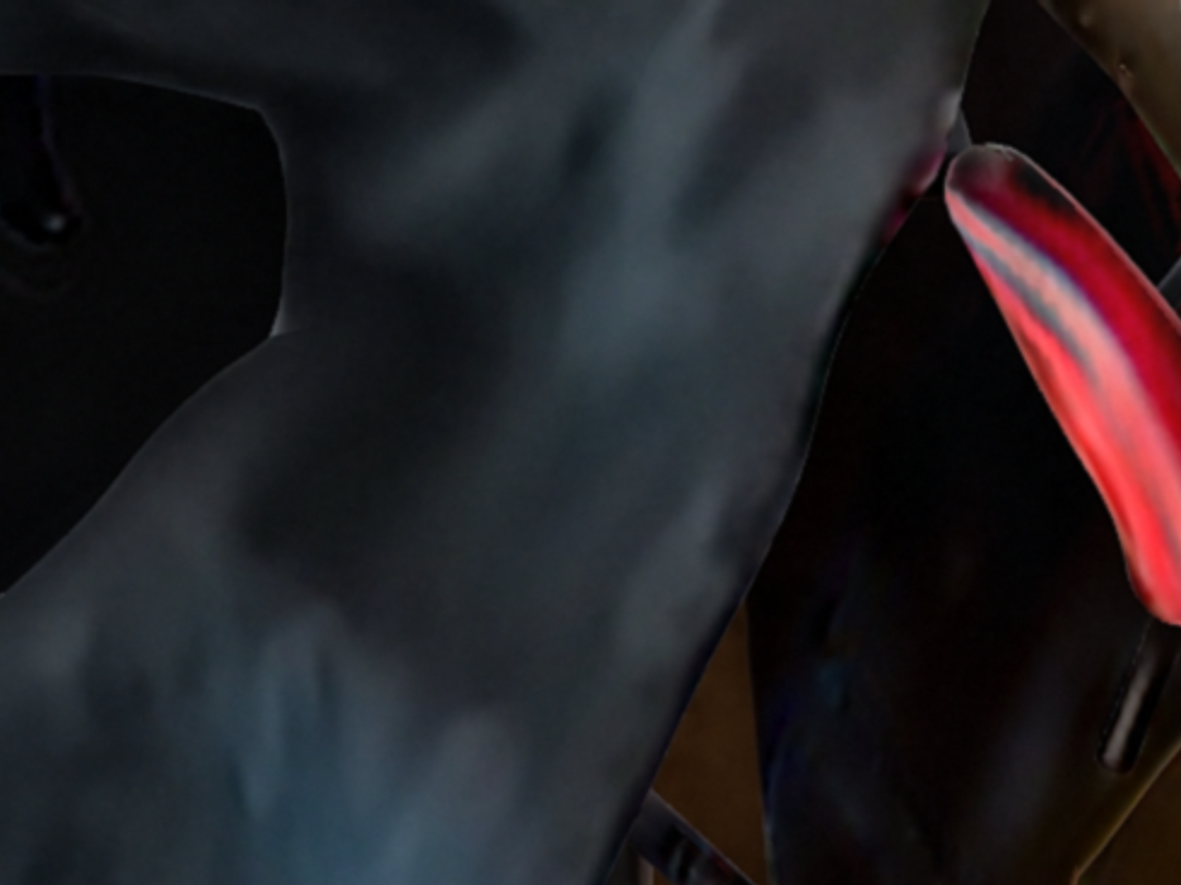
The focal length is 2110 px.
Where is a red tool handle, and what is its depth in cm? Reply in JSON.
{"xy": [1088, 353], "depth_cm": 27.2}
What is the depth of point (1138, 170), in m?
0.362
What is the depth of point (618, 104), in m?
0.293
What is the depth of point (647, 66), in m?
0.292
